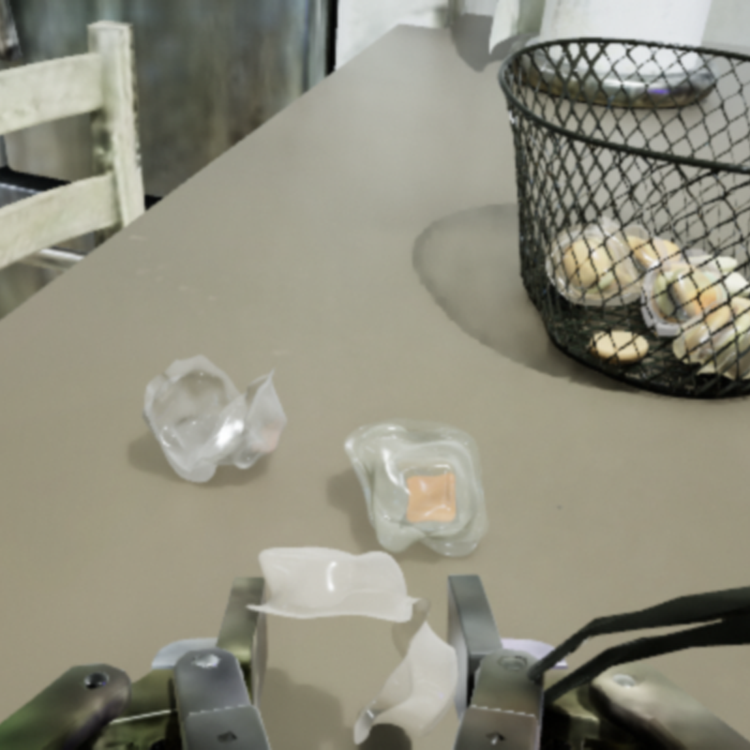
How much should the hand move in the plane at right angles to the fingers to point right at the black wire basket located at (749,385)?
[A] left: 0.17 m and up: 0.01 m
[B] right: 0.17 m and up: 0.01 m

B

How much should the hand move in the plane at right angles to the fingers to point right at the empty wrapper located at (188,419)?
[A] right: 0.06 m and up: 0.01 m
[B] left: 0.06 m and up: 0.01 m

B

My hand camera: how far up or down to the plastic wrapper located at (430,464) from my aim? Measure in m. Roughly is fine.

Up: 0.01 m

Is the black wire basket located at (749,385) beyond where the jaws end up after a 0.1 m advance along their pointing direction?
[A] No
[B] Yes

B

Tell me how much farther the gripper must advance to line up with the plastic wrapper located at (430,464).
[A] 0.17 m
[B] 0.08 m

B

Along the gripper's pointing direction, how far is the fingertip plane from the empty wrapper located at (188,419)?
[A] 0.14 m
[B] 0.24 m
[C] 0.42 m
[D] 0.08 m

A

